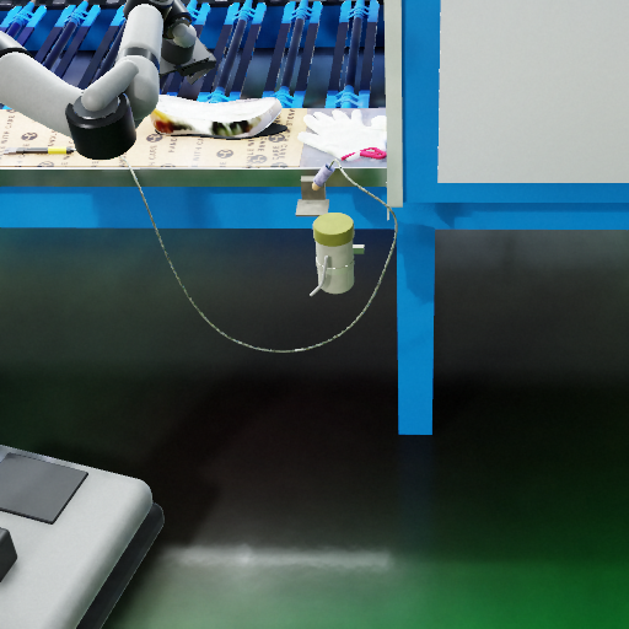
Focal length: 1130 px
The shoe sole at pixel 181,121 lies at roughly 2.24m from the camera.
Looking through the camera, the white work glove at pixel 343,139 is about 2.20m away.
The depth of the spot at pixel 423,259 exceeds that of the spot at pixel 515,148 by 0.39m.
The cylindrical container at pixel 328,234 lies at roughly 2.05m from the camera.
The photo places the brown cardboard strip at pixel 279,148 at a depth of 2.20m.
